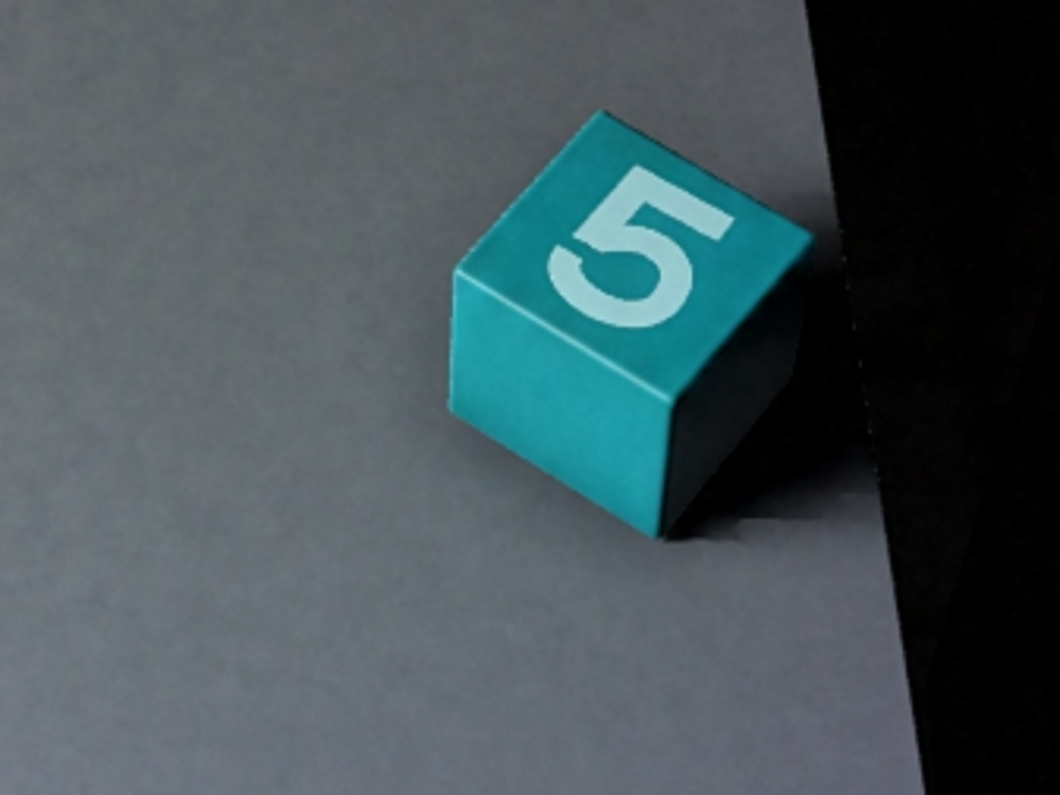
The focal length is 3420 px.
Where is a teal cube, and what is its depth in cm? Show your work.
Position in the image: (614, 306)
Opposite edges: (534, 464), (715, 176)
Size in the image = sqrt((715 - 534)^2 + (464 - 176)^2) = 340 px
True size ≈ 4.0 cm
Distance from the camera = focal length * true size / size in the image = 3420 * 4.0 / 340 = 40.2 cm
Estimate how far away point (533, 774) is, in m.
0.38
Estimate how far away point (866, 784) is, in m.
0.38
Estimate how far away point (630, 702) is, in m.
0.38
